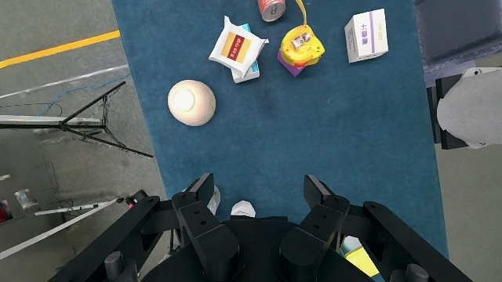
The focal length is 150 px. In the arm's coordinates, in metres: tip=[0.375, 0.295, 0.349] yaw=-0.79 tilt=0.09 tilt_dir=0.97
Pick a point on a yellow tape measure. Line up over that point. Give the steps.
Yellow tape measure: at (300, 41)
Going straight down, the gripper lands at: (259, 147)
Error right in the picture ≈ 0.076 m
Error up in the picture ≈ 0.217 m
Picture right, in the arm's axes = (cos(yaw), sin(yaw)) = (cos(-0.79), sin(-0.79)) = (0.704, -0.710)
Picture up, in the arm's axes = (-sin(yaw), cos(yaw)) = (0.710, 0.704)
Move = error right × picture right + error up × picture up = 0.076 × (0.704, -0.710) + 0.217 × (0.710, 0.704) = (0.208, 0.099) m
Target = tip + move = (0.375, 0.295) + (0.208, 0.099) = (0.583, 0.394) m
Length of the move = √(0.208² + 0.099²) = 0.230 m
Lined up to begin with (within 0.02 m)? 0.230 ≥ 0.02, so no
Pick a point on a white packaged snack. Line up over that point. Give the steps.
White packaged snack: at (244, 48)
Going straight down, the gripper lands at: (259, 147)
Error right in the picture ≈ -0.034 m
Error up in the picture ≈ 0.217 m
Picture right, in the arm's axes = (cos(yaw), sin(yaw)) = (cos(-0.79), sin(-0.79)) = (0.704, -0.710)
Picture up, in the arm's axes = (-sin(yaw), cos(yaw)) = (0.710, 0.704)
Move = error right × picture right + error up × picture up = -0.034 × (0.704, -0.710) + 0.217 × (0.710, 0.704) = (0.130, 0.177) m
Target = tip + move = (0.375, 0.295) + (0.130, 0.177) = (0.505, 0.472) m
Length of the move = √(0.130² + 0.177²) = 0.220 m
Lined up to begin with (within 0.02 m)? 0.220 ≥ 0.02, so no
